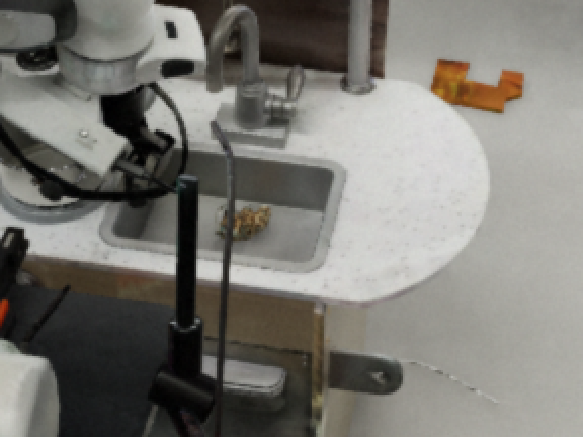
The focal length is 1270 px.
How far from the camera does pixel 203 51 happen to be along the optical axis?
1.141 m

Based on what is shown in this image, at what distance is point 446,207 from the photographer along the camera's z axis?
1.449 meters

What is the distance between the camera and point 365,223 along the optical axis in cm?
143.0

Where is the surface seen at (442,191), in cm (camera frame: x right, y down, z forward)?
(17.5, -3.2, 146.8)

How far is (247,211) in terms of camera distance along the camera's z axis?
4.976 ft

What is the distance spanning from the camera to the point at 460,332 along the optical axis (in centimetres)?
205.8

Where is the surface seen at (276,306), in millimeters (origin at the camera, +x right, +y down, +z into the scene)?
(-16, 95, 1381)

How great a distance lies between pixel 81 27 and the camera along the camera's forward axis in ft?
3.479

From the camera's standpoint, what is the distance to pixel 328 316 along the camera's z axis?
1.404 metres

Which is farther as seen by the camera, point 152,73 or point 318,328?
point 318,328

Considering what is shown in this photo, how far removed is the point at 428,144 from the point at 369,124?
0.259 ft

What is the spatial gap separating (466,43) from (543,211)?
0.510 metres

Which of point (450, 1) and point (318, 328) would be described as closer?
point (318, 328)

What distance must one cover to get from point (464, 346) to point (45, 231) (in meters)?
0.846

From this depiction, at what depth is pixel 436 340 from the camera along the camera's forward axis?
2.046 m

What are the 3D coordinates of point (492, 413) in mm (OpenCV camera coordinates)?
(309, 299, 1943)

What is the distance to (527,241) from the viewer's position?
220.5cm

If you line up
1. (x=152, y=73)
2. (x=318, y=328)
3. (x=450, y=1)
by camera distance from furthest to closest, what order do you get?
(x=450, y=1)
(x=318, y=328)
(x=152, y=73)

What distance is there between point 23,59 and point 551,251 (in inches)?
39.43

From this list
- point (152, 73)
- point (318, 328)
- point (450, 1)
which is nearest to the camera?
point (152, 73)

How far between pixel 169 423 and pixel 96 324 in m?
0.459

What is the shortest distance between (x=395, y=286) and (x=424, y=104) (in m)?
0.314
